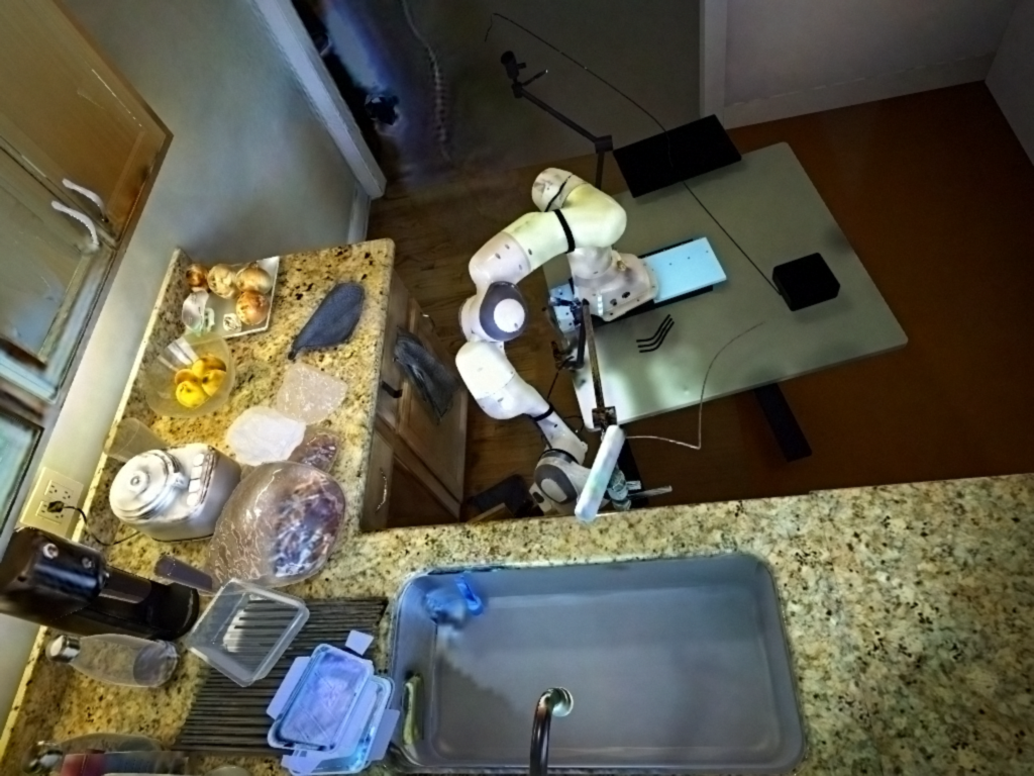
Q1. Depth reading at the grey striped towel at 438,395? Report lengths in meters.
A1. 2.00 meters

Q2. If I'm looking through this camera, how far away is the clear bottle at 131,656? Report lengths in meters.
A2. 1.28 meters

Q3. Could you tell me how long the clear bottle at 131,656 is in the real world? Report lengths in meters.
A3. 0.27 meters

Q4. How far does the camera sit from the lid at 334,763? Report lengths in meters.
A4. 1.20 meters

